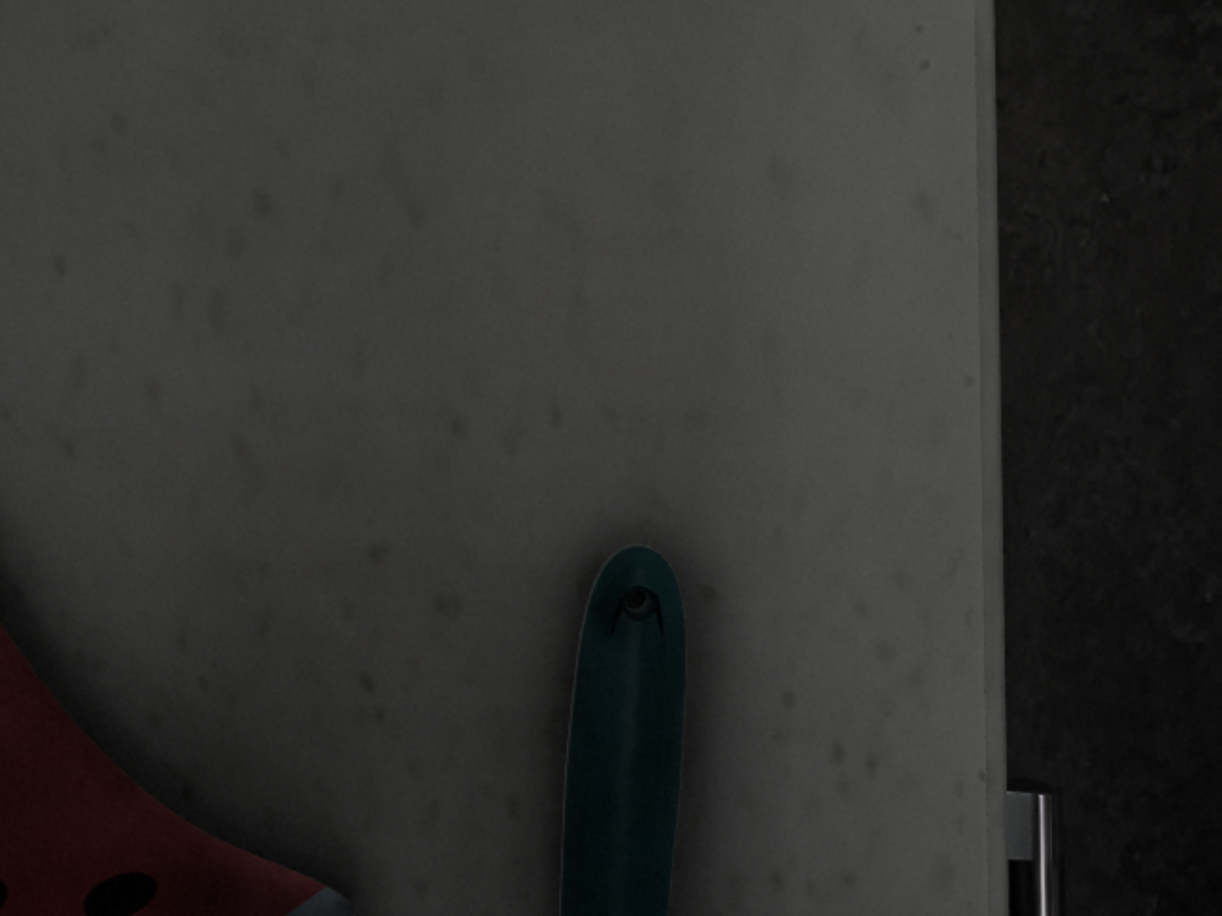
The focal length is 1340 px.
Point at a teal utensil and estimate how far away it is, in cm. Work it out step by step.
Location: (639, 712)
Edges: (568, 728), (683, 734)
Apparent size = sqrt((683 - 568)^2 + (734 - 728)^2) = 115 px
True size ≈ 1.6 cm
Depth = focal length * true size / apparent size = 1340 * 1.6 / 115 = 18.6 cm
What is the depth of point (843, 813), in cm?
19.5
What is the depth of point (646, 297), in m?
0.204
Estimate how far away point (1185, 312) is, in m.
0.989
